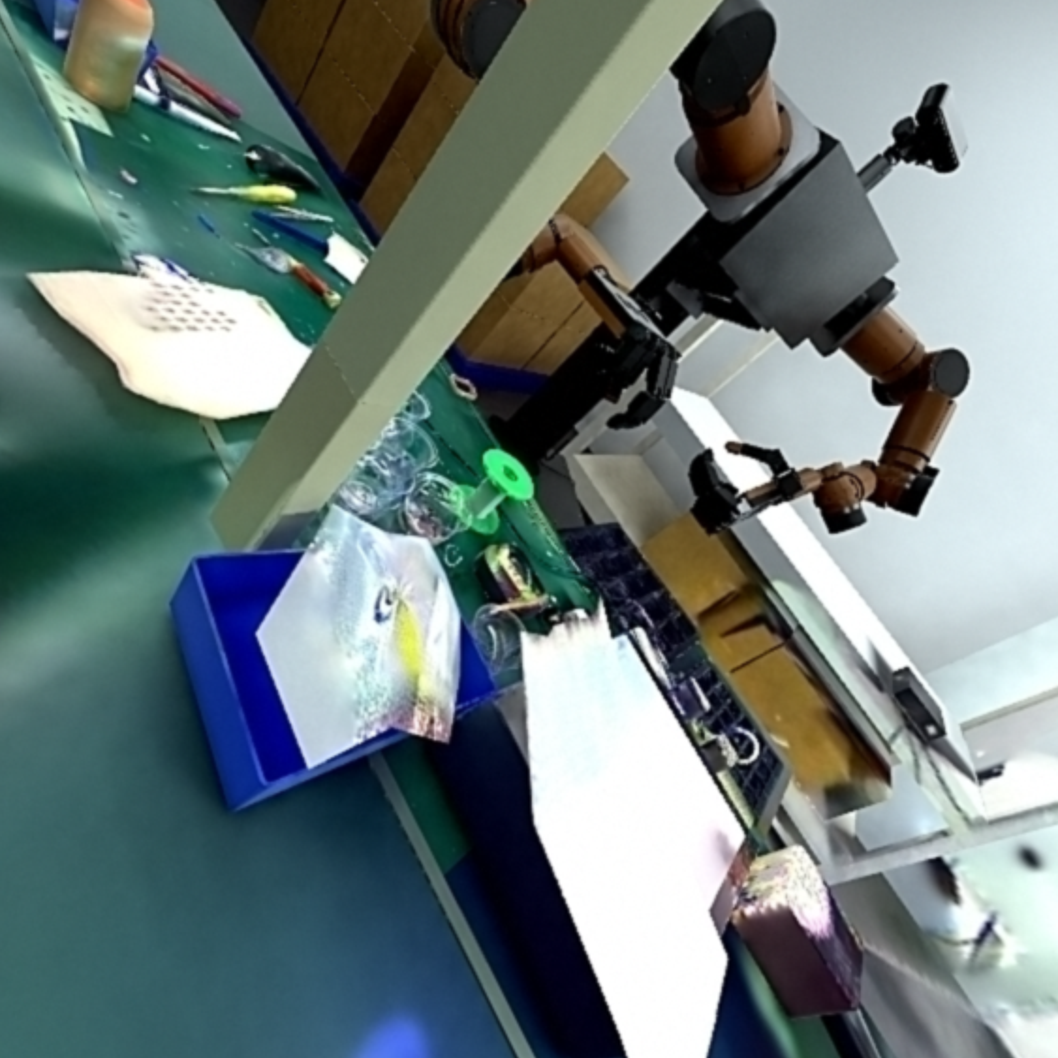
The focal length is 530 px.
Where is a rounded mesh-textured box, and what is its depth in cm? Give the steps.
Position in the image: (527, 591)
Endpoints: (490, 547), (529, 617)
Apparent size = sqrt((529 - 490)**2 + (617 - 547)**2) = 80 px
Actual size ~ 9.4 cm
Distance = focal length * actual size / apparent size = 530 * 9.4 / 80 = 62.3 cm
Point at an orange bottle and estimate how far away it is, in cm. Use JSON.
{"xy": [102, 17], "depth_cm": 59.1}
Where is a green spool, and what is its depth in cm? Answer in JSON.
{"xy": [517, 478], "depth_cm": 66.1}
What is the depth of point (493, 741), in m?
0.41
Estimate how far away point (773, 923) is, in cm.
55.8
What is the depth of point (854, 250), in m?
1.10
